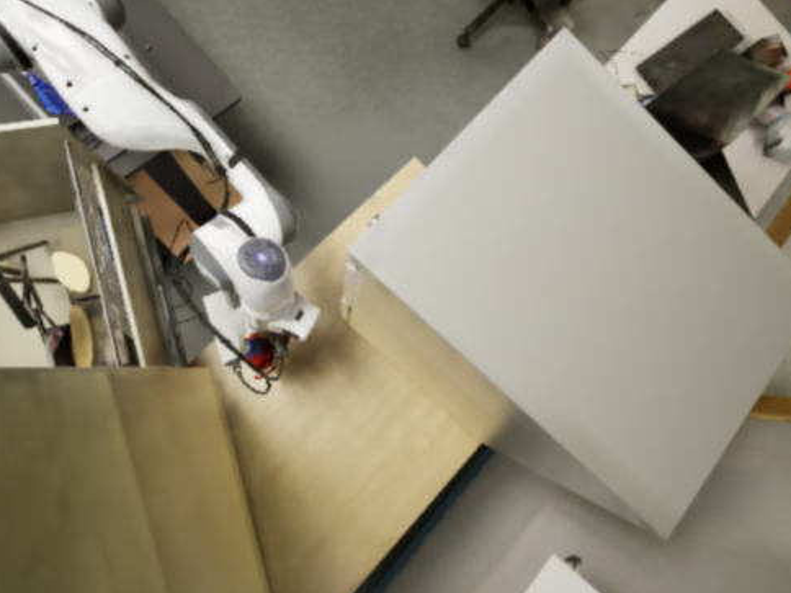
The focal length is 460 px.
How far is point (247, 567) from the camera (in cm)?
92.0
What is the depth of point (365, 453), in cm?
110.7
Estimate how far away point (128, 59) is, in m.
0.60
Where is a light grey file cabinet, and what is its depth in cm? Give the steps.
Pixel: (647, 355)
Endpoints: (438, 156), (726, 445)
Apparent size = √((726 - 438)² + (445 - 156)²) = 408 px
Actual size ≈ 46.7 cm
Distance = focal length · actual size / apparent size = 460 · 46.7 / 408 = 52.7 cm
